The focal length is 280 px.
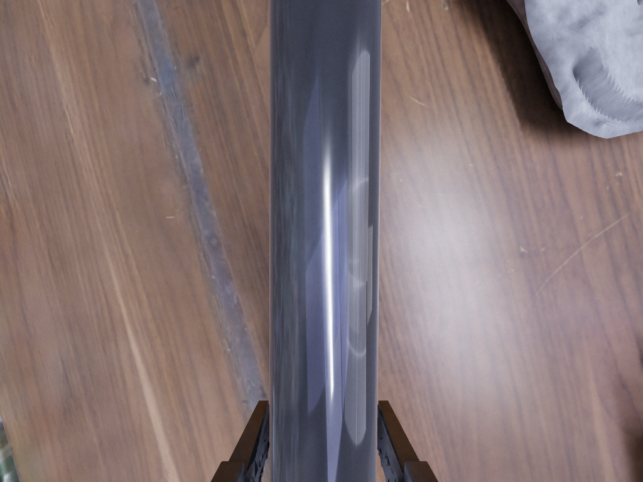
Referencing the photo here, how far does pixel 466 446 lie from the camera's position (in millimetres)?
209

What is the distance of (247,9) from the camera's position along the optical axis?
21.3 cm

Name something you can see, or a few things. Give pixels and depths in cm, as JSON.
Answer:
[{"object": "shiny dark grey cylinder", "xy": [326, 351], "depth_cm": 9.3}]

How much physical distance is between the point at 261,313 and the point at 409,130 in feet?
0.59

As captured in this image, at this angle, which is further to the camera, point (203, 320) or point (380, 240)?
point (203, 320)

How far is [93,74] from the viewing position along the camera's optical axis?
23.7 centimetres

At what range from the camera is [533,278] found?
7.62 inches

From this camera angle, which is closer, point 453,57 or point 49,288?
point 453,57

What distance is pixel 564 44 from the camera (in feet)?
0.48

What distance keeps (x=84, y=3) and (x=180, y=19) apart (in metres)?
0.09

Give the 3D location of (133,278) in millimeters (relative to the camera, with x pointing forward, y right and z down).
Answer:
(245, -165, 33)

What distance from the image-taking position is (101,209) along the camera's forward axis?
24.5cm

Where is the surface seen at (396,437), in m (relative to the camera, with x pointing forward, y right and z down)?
(0.104, 0.028, 0.073)

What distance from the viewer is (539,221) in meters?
0.19

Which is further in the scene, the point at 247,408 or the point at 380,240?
the point at 247,408

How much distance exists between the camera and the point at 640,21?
0.14 meters

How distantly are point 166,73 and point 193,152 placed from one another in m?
0.07

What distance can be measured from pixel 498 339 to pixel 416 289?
6.6cm
